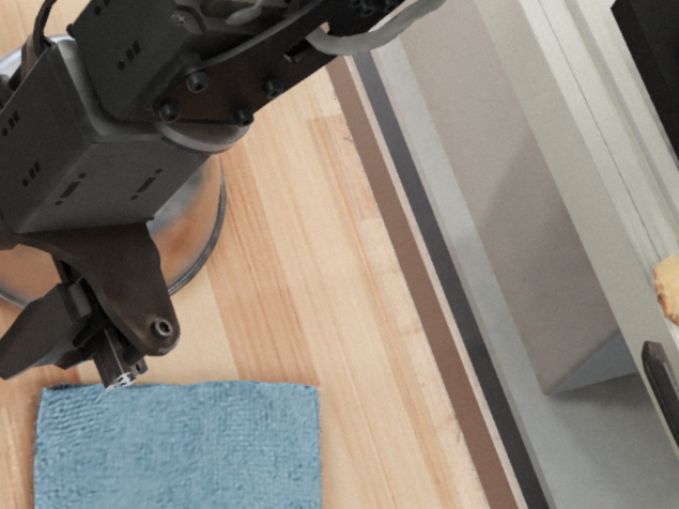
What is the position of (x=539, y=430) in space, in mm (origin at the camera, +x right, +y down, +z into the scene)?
(136, 120, 882)

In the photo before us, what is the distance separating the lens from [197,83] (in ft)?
0.914

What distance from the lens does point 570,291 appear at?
82.2 centimetres

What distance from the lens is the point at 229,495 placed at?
471 mm

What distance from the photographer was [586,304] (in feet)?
2.644

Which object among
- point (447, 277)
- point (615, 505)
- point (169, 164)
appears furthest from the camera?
point (447, 277)

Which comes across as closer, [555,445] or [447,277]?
[555,445]

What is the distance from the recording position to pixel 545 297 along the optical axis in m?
0.855

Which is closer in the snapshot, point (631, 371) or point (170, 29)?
point (170, 29)

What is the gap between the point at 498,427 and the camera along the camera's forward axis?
1.083m

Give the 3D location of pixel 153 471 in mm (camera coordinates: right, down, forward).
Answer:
(-69, 80, 470)

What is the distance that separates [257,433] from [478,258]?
469mm

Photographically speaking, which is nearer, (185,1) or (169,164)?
(185,1)

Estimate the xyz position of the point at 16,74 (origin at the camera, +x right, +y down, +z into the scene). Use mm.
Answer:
(-94, -53, 367)

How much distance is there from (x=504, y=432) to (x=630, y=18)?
1.769ft

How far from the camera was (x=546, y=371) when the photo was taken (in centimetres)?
87.7

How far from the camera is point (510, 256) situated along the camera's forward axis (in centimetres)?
89.1

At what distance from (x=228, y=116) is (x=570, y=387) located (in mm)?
626

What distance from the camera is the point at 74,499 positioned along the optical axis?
18.07 inches

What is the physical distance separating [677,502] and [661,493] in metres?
0.012

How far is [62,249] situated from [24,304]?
0.170m

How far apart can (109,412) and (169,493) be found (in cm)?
3.8

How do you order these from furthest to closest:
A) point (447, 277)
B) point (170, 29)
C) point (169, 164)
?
point (447, 277) → point (169, 164) → point (170, 29)
